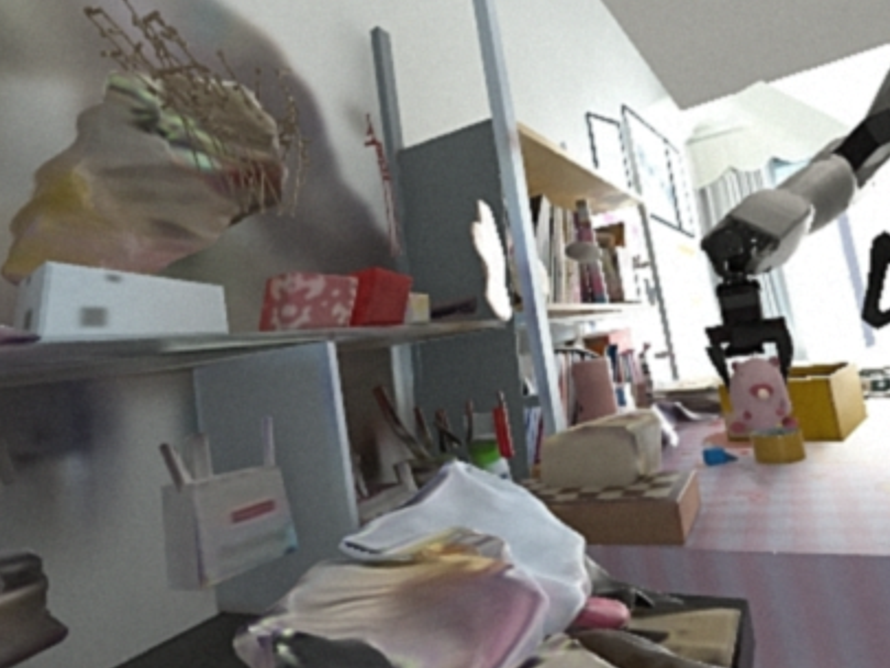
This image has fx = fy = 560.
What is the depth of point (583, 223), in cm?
144.9
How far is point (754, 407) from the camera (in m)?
0.702
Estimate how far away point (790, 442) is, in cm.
93.8
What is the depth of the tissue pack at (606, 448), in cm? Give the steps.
Physical span: about 17.3 cm
Opposite edges: (540, 451), (661, 446)
Apparent span = sqrt((661 - 540)^2 + (451 - 446)^2) = 121 px
Depth = focal length * physical span / apparent span = 560 * 17.3 / 121 = 80.1 cm
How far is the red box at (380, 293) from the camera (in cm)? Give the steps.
Physical span: about 7.2 cm
Opposite edges: (379, 268), (382, 325)
Apparent span = sqrt((382 - 379)^2 + (325 - 268)^2) = 57 px
Depth = focal length * physical span / apparent span = 560 * 7.2 / 57 = 70.7 cm
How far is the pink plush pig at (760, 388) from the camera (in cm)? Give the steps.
Physical span: about 9.7 cm
Opposite edges: (757, 353), (764, 430)
Apparent span = sqrt((764 - 757)^2 + (430 - 353)^2) = 77 px
Depth = focal length * physical span / apparent span = 560 * 9.7 / 77 = 70.5 cm
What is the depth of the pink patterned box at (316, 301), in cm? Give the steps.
Physical span: about 9.8 cm
Opposite edges: (263, 301), (353, 301)
Apparent span = 353 - 263 = 90 px
Depth = focal length * physical span / apparent span = 560 * 9.8 / 90 = 61.0 cm
